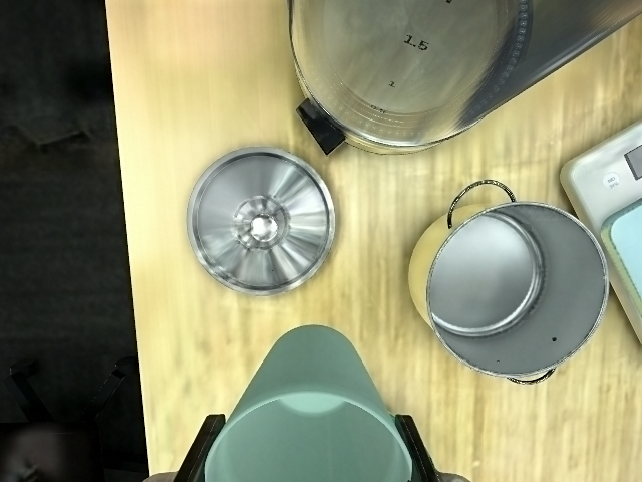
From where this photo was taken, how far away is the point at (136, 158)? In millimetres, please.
251 mm or so.
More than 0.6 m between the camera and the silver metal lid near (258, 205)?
No.
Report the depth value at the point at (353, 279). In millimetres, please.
263 mm or so.
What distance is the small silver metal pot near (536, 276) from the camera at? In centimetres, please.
Looks like 26.0 cm.
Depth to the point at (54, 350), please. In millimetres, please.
1049 mm or so.
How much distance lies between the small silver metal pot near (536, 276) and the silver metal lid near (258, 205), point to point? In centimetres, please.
Best guess: 23.5 cm.
